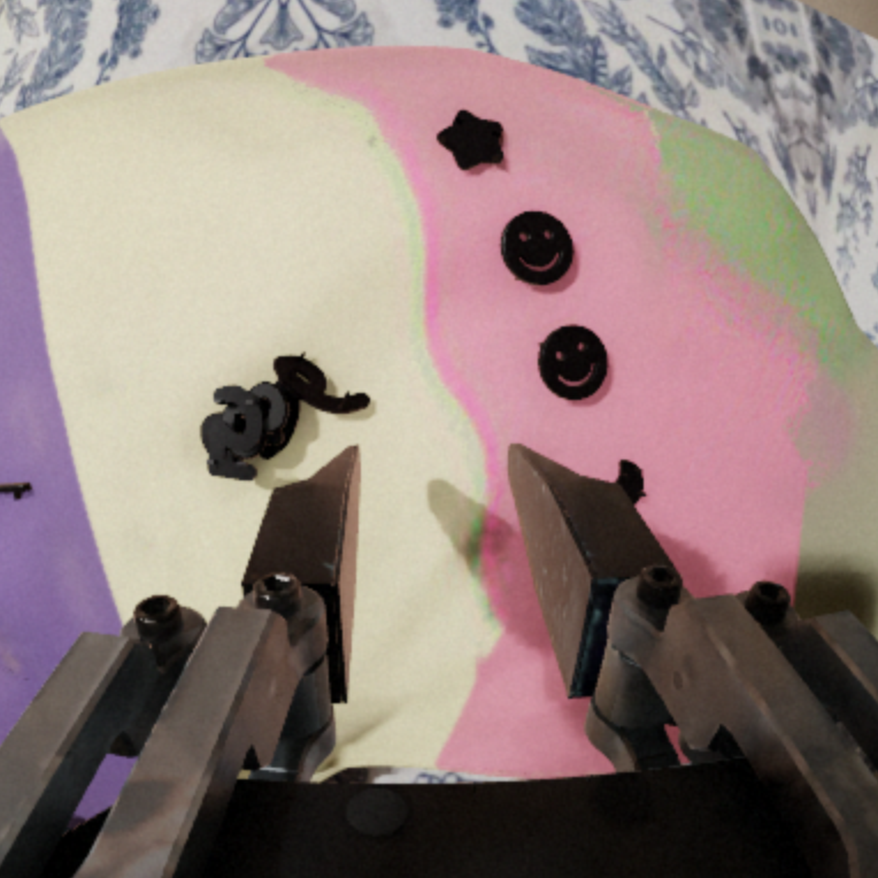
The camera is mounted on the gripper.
**Is the fingertip distance to the black number at pixel x=313, y=391 shorter than 80 mm? (Y/N)**
Y

**Is the fingertip distance to the black star at pixel x=458, y=139 shorter than 40 mm? (Y/N)**
N

**Is the fingertip distance to the black smiley at pixel x=557, y=240 shorter than 100 mm? (Y/N)**
Y

**Is the fingertip distance to the spot at pixel x=520, y=180 shorter than 37 mm? (Y/N)**
N

**Is the fingertip distance to the spot at pixel x=136, y=311 shorter than 36 mm? (Y/N)**
N

